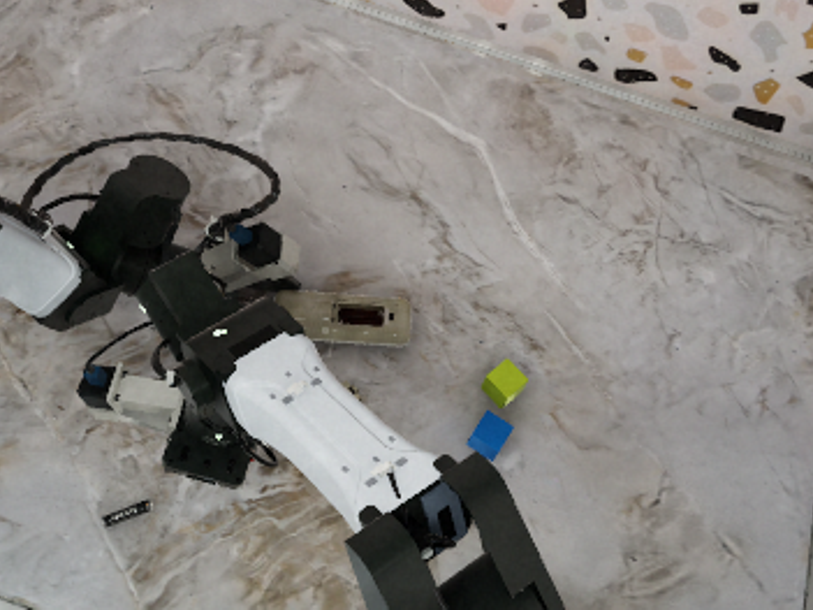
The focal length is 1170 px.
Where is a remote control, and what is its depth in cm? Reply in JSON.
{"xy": [369, 325], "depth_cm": 112.0}
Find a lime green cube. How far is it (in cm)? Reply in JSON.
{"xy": [496, 388], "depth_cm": 110.1}
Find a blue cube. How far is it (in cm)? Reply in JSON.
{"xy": [499, 432], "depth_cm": 107.8}
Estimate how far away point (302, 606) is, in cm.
100.8
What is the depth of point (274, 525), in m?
1.038
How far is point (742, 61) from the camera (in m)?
1.263
